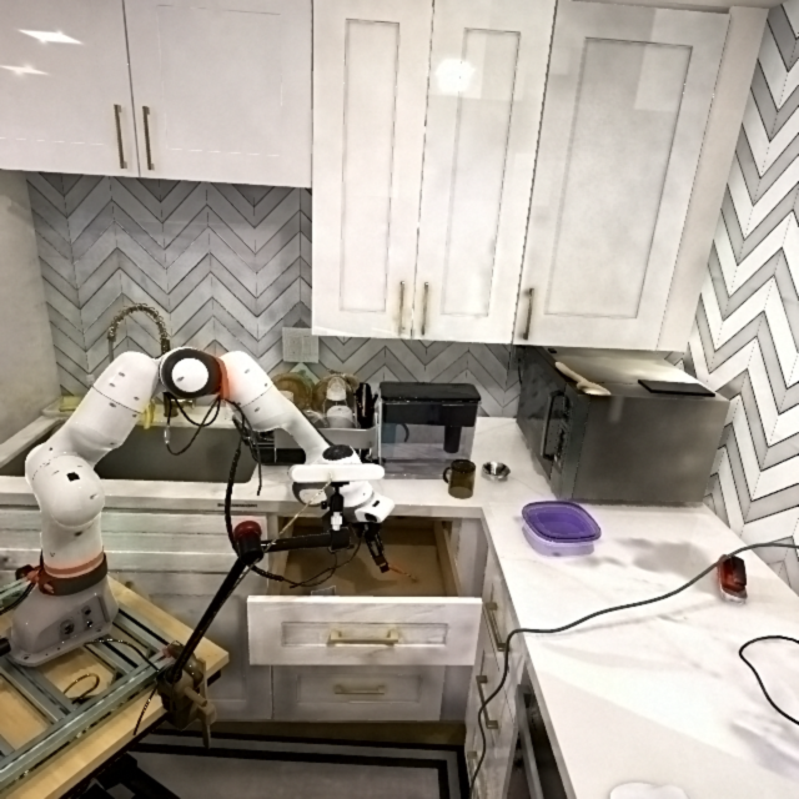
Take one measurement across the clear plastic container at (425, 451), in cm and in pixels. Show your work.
Actual size ≈ 27.5 cm
Opposite edges: (378, 432), (473, 445)
Size in the image = √((473 - 378)² + (445 - 432)²) = 96 px
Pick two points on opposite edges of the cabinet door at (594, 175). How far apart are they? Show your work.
Actual size ≈ 44.7 cm
Opposite edges: (534, 167), (691, 188)
Size in the image = √((691 - 534)² + (188 - 167)²) = 158 px
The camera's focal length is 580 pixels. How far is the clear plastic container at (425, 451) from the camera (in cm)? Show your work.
Distance from the camera = focal length × actual size / size in the image = 580 × 27.5 / 96 = 166.1 cm
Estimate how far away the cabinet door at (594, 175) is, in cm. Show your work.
Distance from the camera = focal length × actual size / size in the image = 580 × 44.7 / 158 = 164.1 cm
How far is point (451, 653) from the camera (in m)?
1.331
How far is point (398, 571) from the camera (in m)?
1.485
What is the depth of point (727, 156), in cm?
156.9
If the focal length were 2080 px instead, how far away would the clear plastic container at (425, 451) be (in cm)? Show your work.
Distance from the camera = focal length × actual size / size in the image = 2080 × 27.5 / 96 = 595.8 cm
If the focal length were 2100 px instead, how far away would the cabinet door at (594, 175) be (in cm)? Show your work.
Distance from the camera = focal length × actual size / size in the image = 2100 × 44.7 / 158 = 594.1 cm
